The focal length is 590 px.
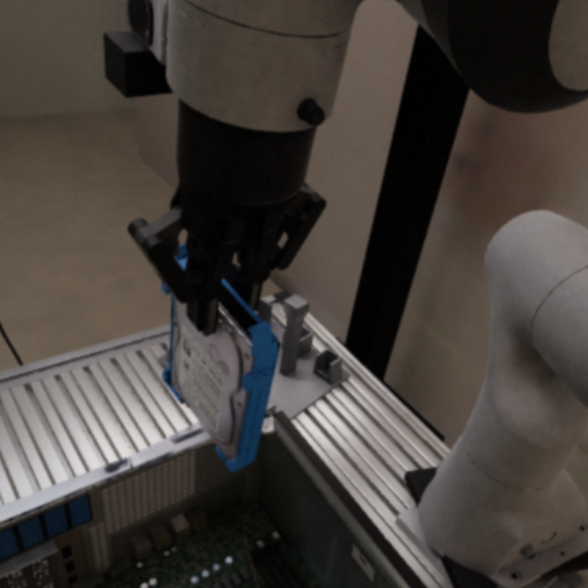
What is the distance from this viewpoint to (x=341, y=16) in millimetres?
275

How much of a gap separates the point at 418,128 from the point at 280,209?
1091 mm

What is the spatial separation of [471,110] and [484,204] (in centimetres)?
24.4

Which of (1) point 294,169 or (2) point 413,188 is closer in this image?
(1) point 294,169

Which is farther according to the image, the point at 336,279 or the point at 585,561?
the point at 336,279

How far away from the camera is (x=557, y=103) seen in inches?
9.31

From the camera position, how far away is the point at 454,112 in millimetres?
1381

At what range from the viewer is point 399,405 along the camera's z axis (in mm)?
903

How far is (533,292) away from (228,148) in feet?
1.072

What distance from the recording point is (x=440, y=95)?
52.12 inches

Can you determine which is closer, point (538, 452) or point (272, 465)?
point (538, 452)

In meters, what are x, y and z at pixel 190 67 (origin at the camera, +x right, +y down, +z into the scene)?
(-0.046, -0.104, 0.284)

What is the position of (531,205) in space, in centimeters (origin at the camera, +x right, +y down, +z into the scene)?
(60.3, -22.2, 146.1)

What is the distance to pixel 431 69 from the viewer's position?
1310 millimetres

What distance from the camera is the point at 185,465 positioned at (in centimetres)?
58.9

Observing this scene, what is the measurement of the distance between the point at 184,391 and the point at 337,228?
5.480ft

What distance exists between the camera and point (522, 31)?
0.205 meters

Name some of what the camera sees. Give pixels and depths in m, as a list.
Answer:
- blue drive caddy (234, 378): 0.426 m
